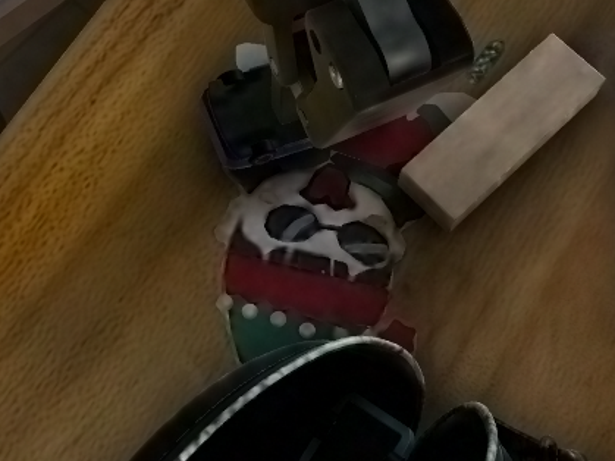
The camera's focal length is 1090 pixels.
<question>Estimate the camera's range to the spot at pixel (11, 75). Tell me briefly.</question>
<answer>Estimated at 1405 millimetres.</answer>
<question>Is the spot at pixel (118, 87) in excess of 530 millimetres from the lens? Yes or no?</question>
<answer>no</answer>
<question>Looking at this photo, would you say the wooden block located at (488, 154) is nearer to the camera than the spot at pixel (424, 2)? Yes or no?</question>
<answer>no</answer>
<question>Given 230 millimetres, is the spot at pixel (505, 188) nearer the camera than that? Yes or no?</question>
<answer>no</answer>
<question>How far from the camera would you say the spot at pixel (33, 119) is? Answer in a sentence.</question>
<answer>That's 386 millimetres.</answer>
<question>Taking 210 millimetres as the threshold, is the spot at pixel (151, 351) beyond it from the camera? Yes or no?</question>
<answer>yes</answer>
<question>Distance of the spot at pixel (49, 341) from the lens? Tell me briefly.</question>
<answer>362 millimetres from the camera.</answer>
